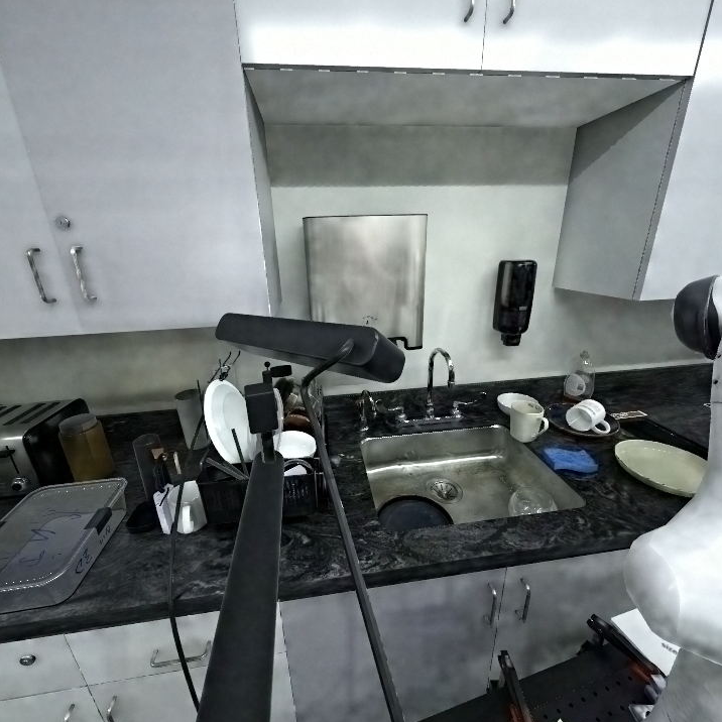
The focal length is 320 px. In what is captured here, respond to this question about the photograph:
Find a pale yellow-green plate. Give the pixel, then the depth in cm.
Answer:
(667, 470), 91.3 cm

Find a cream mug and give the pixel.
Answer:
[527,431]

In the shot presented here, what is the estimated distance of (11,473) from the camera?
83.4cm

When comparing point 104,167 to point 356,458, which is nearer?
point 104,167

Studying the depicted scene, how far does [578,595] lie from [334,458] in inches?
26.79

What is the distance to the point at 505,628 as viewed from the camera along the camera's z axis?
2.593 ft

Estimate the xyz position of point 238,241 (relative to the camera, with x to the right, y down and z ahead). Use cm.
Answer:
(-26.2, -25.6, 68.0)

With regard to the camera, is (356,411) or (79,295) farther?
(356,411)

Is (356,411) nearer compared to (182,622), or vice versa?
(182,622)

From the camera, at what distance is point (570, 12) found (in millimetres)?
633

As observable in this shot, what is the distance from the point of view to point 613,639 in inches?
24.51

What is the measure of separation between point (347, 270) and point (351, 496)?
1.941 feet

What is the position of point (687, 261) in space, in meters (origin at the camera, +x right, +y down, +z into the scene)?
(0.844, -0.259, 0.852)

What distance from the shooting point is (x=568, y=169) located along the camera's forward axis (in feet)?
3.442

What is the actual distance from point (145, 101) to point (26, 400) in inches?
40.19

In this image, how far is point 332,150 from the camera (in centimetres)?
92.7

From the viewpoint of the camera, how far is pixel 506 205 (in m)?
1.056

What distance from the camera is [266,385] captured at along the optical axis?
0.244 meters

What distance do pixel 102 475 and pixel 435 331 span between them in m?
1.127
